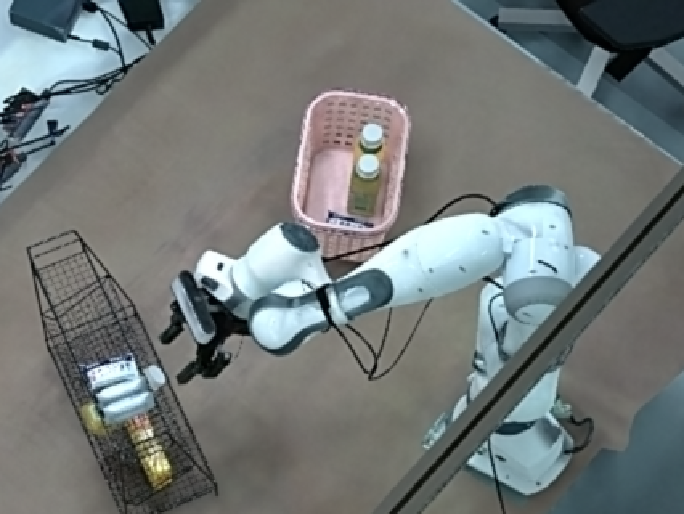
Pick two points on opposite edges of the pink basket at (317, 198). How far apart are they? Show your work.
True size ≈ 19.2 cm
Opposite edges: (297, 166), (401, 182)
Size in the image = √((401 - 297)² + (182 - 166)²) = 105 px
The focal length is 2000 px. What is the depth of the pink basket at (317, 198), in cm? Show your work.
Distance from the camera = focal length × true size / size in the image = 2000 × 19.2 / 105 = 365.7 cm
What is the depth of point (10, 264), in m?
3.82
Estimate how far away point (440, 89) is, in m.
3.92
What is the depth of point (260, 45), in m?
3.96
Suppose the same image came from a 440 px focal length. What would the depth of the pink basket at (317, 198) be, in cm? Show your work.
Distance from the camera = focal length × true size / size in the image = 440 × 19.2 / 105 = 80.5 cm
